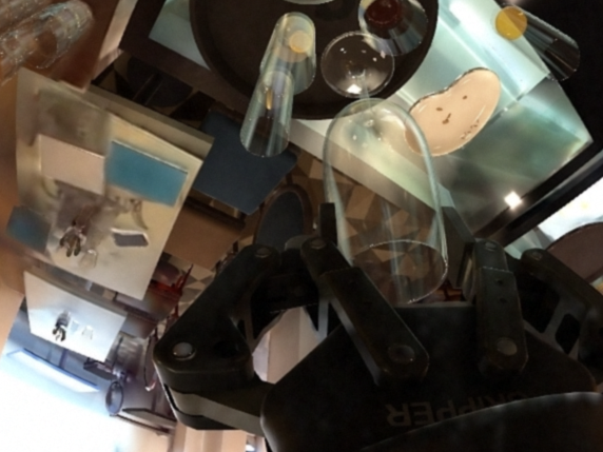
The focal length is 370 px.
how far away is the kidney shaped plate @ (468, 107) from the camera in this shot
54.8 cm.
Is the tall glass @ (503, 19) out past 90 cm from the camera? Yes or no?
No.
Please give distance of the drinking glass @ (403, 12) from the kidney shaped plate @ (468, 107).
20.5 cm.
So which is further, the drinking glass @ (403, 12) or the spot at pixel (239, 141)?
The spot at pixel (239, 141).
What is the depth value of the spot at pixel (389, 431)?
6.1 cm.
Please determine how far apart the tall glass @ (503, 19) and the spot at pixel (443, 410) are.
53.8 cm.
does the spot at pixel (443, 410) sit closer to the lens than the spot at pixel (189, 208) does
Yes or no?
Yes.
